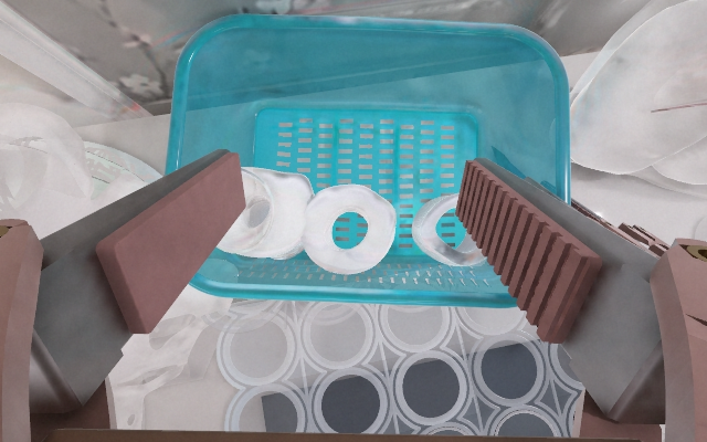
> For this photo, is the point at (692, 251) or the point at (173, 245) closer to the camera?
point at (692, 251)
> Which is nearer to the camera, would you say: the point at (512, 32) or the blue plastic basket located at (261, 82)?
point at (512, 32)
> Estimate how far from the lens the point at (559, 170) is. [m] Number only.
0.222
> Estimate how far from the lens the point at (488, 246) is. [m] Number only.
0.080
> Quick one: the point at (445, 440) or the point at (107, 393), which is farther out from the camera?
point at (107, 393)
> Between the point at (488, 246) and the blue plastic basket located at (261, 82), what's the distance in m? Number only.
0.265
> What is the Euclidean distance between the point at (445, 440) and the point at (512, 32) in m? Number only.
0.287
